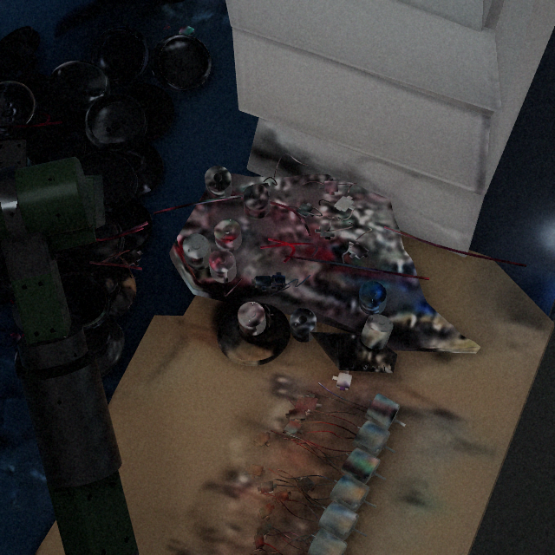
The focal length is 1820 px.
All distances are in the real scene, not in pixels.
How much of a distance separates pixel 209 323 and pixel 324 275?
11.6cm

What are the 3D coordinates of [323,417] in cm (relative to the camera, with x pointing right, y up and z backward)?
(4.1, -12.4, -162.0)

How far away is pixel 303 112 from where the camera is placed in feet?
5.18

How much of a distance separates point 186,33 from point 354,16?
1.391ft

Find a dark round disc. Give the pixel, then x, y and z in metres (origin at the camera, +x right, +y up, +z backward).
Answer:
(120,66), at (-0.153, 0.206, -1.777)

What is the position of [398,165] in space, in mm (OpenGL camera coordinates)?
(106, 98, -1591)

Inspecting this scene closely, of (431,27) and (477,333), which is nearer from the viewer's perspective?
(431,27)

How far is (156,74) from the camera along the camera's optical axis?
175.4cm

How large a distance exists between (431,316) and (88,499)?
1.293ft

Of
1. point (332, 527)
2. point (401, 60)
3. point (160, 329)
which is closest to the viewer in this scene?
point (401, 60)

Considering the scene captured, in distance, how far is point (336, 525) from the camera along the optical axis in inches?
61.20

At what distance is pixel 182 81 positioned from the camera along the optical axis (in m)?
1.77

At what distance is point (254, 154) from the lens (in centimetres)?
170.8

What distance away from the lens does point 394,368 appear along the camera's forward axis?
1620 mm

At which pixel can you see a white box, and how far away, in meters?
[316, 107], 1.562 meters

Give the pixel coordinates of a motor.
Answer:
[373, 325]

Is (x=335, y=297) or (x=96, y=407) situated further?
(x=335, y=297)

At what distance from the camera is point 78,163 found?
135.6 centimetres

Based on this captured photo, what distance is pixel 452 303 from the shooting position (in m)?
1.66

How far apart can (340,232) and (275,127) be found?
11.2 cm
